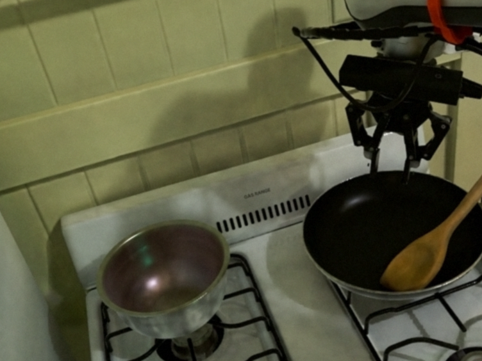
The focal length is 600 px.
the silver bowl at <160, 302>_width ... 6.7 inches
the silver bowl at <160, 302> distance from viewpoint ... 33.8 inches
